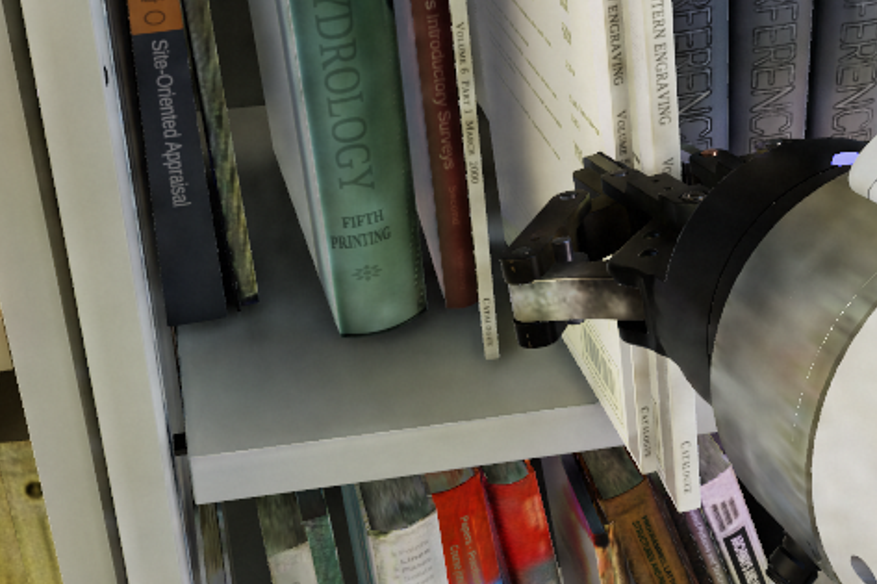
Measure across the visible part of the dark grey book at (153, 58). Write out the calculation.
Real size ≈ 2.0 cm
Endpoints: (134, 61), (187, 53)
Apparent size = √((187 − 134)² + (61 − 53)²) = 54 px
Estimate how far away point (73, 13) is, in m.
0.404
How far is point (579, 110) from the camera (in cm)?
47.3
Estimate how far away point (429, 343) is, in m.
0.594
